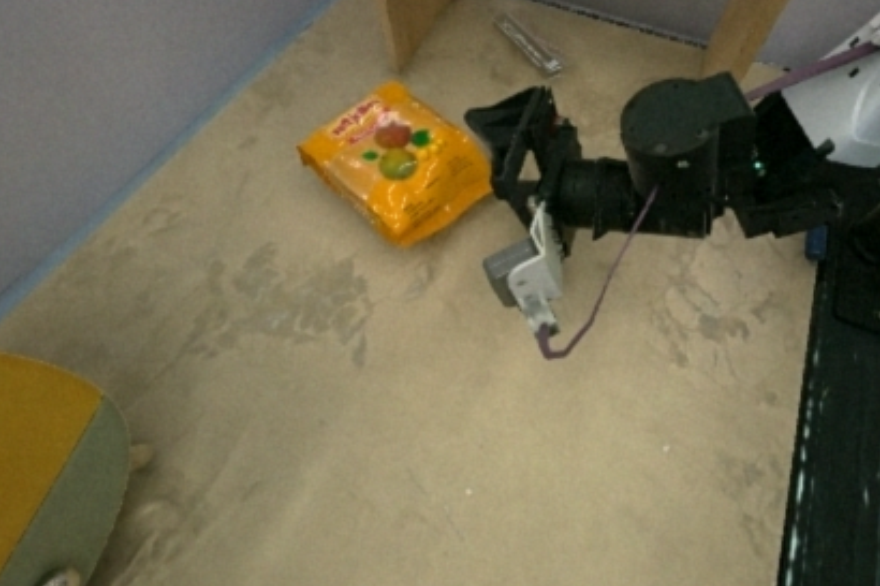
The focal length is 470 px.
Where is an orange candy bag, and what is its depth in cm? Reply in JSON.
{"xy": [380, 170], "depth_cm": 44.8}
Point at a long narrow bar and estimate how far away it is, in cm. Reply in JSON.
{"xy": [520, 35], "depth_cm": 62.5}
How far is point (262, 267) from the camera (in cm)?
46.9
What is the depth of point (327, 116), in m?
0.57
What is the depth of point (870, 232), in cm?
44.9
